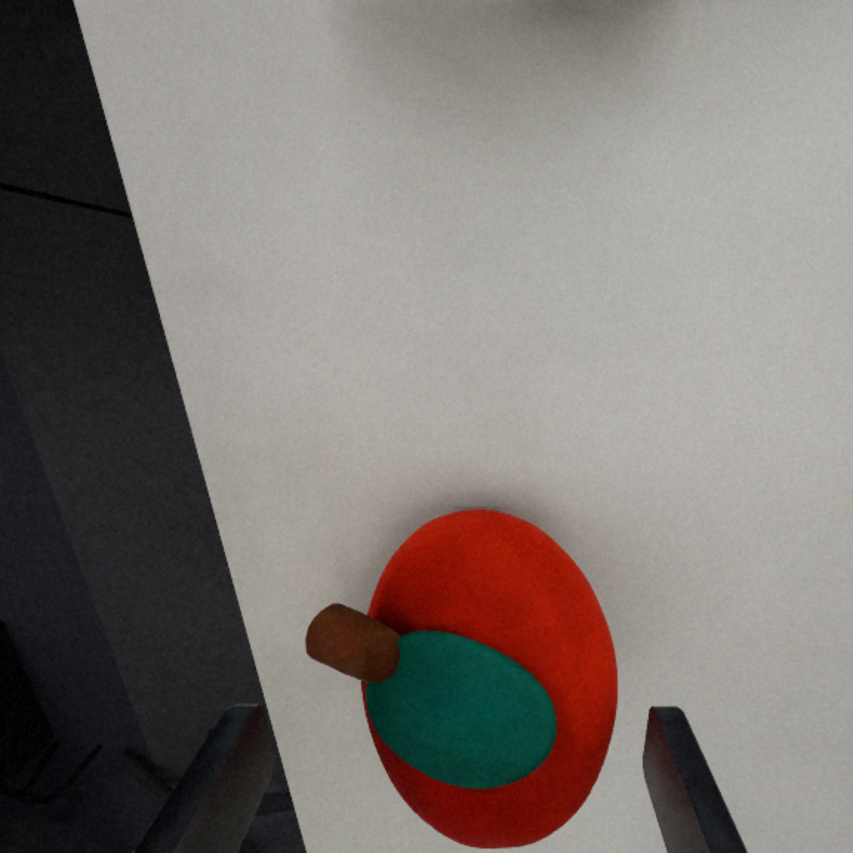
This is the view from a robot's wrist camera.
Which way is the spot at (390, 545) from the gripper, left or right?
Left
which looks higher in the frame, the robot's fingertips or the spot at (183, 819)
The robot's fingertips
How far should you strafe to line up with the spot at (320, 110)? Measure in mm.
Left: 36 mm
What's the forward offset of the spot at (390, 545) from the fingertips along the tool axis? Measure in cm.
4.5 cm
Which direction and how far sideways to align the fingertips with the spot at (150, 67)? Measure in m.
Left: 0.080 m
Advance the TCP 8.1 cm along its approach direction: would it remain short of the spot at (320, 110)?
No
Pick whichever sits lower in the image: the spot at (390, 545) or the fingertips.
The fingertips
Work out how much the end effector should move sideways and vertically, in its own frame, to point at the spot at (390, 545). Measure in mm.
Left: 28 mm, up: 11 mm
